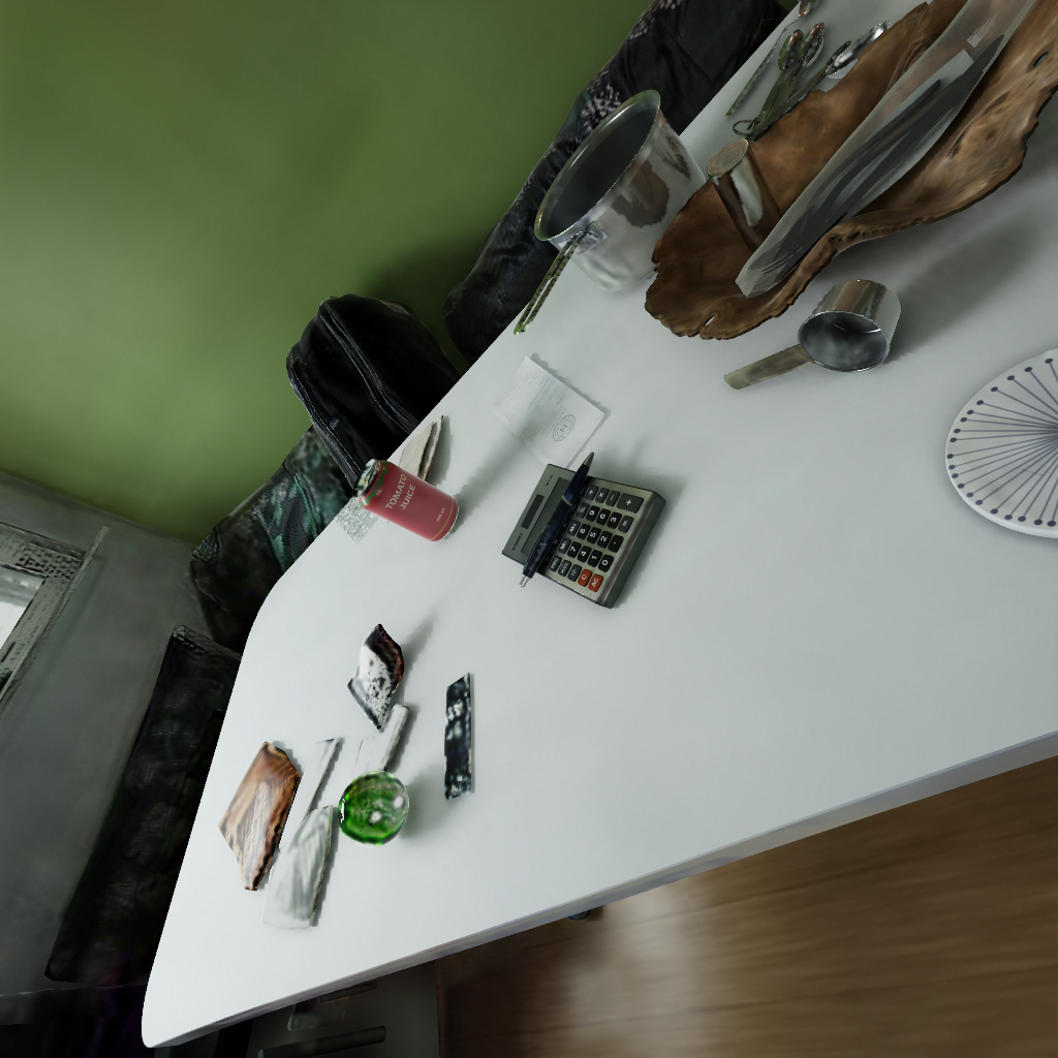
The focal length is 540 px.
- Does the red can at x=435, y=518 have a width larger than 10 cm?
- No.
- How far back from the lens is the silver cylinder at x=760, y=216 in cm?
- Approx. 44.1 cm.
